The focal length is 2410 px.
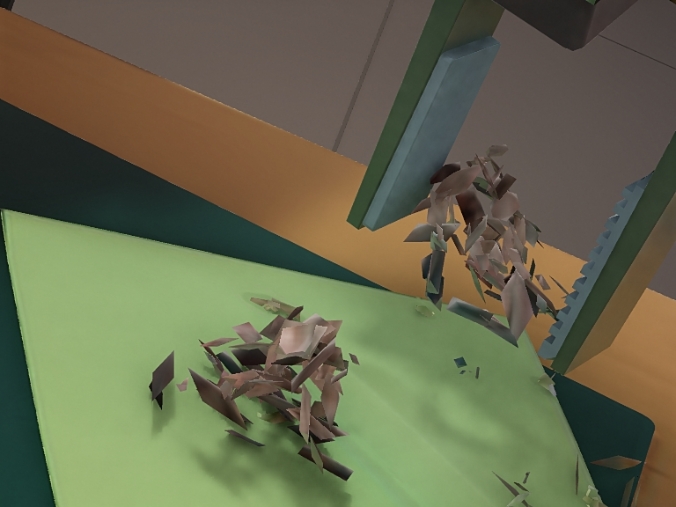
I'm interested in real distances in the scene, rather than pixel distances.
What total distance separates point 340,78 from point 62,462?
6.441 feet

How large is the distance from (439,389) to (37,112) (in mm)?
126

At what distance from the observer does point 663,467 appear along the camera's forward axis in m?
0.566

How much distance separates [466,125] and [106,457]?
1981 millimetres

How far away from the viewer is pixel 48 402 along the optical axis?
19.17 inches

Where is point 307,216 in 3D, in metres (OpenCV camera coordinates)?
(-0.008, -0.009, 0.601)

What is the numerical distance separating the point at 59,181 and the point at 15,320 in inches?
2.44

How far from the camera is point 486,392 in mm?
552

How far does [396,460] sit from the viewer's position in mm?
517

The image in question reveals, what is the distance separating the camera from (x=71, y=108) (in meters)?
0.600

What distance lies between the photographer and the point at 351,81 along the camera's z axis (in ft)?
7.965

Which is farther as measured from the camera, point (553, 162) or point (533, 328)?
point (553, 162)

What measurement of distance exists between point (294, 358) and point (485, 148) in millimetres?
1947

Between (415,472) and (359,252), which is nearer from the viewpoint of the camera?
(415,472)

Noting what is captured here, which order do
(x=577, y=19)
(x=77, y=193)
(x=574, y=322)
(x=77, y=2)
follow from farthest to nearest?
(x=77, y=2)
(x=77, y=193)
(x=574, y=322)
(x=577, y=19)

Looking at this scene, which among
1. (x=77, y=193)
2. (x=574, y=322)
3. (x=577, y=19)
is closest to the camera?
(x=577, y=19)

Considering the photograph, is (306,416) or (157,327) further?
(157,327)

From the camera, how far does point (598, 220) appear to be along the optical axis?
2382 mm

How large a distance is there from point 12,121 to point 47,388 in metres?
0.107

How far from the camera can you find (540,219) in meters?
2.336

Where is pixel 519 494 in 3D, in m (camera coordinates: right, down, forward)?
(0.039, 0.052, 0.522)

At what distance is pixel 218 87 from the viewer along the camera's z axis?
7.565ft

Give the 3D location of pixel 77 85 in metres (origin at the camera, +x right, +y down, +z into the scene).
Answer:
(-0.066, -0.042, 0.611)
